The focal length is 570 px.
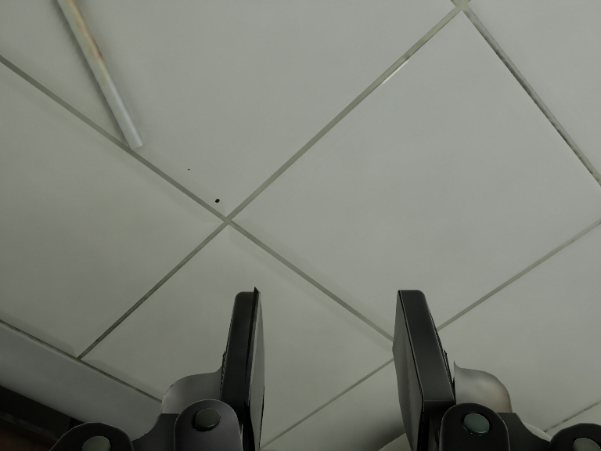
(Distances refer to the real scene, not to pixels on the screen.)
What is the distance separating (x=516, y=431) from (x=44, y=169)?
17.1 cm

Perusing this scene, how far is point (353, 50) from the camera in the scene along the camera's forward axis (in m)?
0.185

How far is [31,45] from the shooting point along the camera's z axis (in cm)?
17.8

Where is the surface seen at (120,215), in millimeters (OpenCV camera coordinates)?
(-68, -4, 216)

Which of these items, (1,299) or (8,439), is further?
(8,439)

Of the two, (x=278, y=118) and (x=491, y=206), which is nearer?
(x=278, y=118)

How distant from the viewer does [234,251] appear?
230mm

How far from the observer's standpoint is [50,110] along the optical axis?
0.624 feet

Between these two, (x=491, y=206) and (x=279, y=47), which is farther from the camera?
(x=491, y=206)

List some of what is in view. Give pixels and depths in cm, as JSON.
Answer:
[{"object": "thin stick", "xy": [116, 102], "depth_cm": 18.5}]

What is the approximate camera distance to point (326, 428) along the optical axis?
0.303 meters

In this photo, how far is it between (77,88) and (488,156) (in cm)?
14.5

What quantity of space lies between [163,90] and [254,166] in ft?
0.135

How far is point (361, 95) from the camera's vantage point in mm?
195

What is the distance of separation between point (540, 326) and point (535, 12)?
148mm

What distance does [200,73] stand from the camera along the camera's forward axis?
0.610 feet

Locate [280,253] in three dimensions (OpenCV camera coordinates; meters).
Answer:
(-0.008, 0.011, 0.232)

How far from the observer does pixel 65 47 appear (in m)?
0.178
